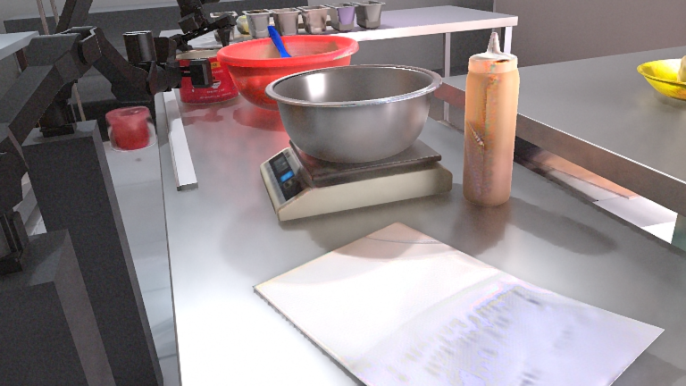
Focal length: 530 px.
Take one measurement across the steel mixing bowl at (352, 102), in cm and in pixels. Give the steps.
Real size ≈ 19.6 cm
Edge pixels: (279, 113), (428, 113)
Size in pixels = 428 - 279 = 149 px
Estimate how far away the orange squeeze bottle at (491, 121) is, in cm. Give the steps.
Real size ≈ 17.3 cm
Edge pixels: (488, 205), (493, 74)
Size in pixels = √((493 - 488)² + (205 - 74)²) = 131 px
Depth = focal length × real size / size in pixels = 530 × 17.3 / 131 = 70.0 cm
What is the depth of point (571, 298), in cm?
49.4
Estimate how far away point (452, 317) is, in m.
0.485
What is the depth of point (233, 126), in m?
1.121
